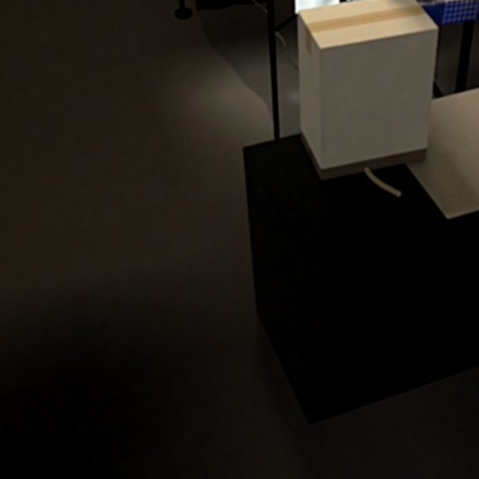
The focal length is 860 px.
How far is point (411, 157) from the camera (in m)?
2.402
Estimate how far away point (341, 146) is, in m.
2.299
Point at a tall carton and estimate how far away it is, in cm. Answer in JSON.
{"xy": [345, 72], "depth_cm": 214.3}
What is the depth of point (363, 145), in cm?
231.9
